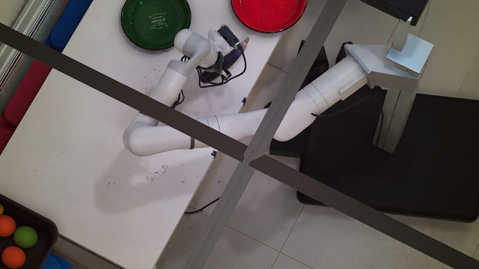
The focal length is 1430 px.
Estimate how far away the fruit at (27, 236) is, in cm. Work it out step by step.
Actual size ≈ 7.2 cm
Opposite edges: (13, 236), (37, 236)
Apparent size = 37 − 13 = 24 px
Distance = focal length × actual size ÷ apparent size = 1430 × 7.2 ÷ 24 = 429.0 cm
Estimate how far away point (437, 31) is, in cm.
517.6
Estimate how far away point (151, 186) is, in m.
4.444
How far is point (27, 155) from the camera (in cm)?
447.6
